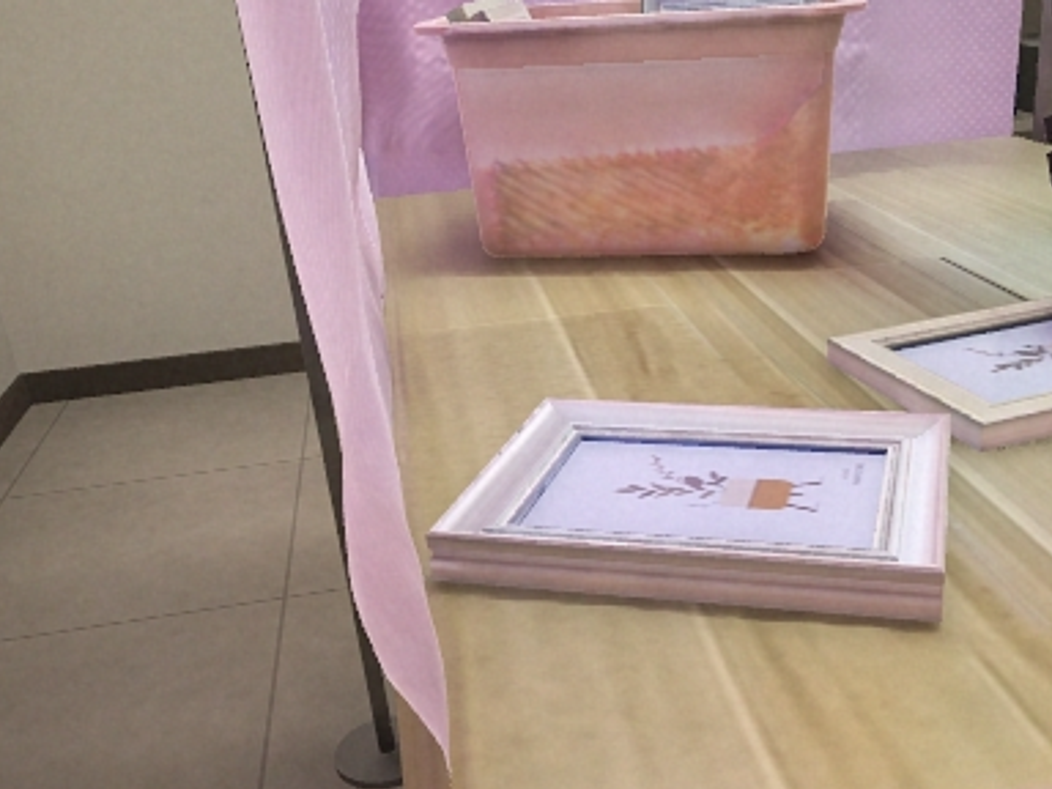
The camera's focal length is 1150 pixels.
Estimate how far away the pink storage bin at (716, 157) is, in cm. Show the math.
True size ≈ 27.1 cm
Opposite edges: (463, 130), (829, 125)
Size in the image = √((829 - 463)² + (130 - 125)²) = 366 px
Distance = focal length × true size / size in the image = 1150 × 27.1 / 366 = 85.2 cm
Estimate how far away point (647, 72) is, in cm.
82.4
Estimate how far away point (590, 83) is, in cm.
83.4
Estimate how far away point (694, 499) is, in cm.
48.2
